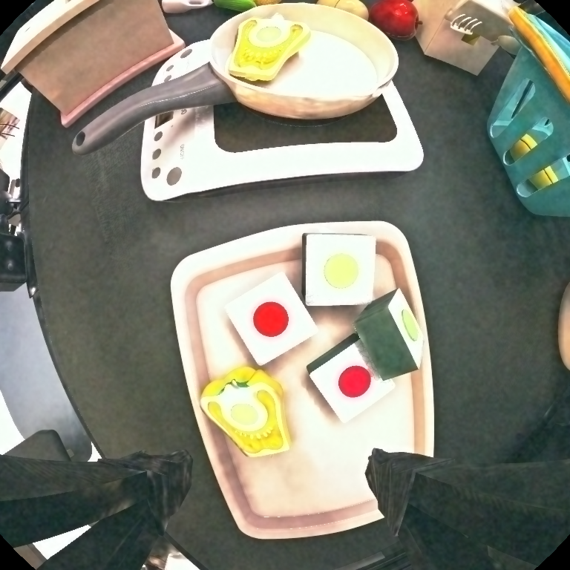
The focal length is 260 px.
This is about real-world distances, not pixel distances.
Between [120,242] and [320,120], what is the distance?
15.7 centimetres

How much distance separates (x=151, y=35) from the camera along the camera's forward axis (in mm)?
143

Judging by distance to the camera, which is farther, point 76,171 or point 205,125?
point 76,171

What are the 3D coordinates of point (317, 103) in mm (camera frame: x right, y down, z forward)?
(16, -89, 106)

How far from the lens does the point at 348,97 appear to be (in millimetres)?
103

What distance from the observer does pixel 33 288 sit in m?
0.156

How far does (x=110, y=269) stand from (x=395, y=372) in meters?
0.194

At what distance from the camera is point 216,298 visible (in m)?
0.155

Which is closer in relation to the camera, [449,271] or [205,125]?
[205,125]

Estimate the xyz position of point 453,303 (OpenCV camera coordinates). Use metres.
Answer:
(0.121, 0.013, 0.160)

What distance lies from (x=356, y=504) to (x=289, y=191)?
0.234 m

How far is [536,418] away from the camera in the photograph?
15.1 cm

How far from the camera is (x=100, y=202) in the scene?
162mm

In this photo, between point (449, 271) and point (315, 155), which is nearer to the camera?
point (315, 155)

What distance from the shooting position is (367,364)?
0.436 feet

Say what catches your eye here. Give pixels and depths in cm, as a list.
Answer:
- box (140, 35): 13.6 cm
- sushi slice (384, 326): 11.8 cm

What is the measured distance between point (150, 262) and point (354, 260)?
0.129m

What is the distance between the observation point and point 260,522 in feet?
0.450
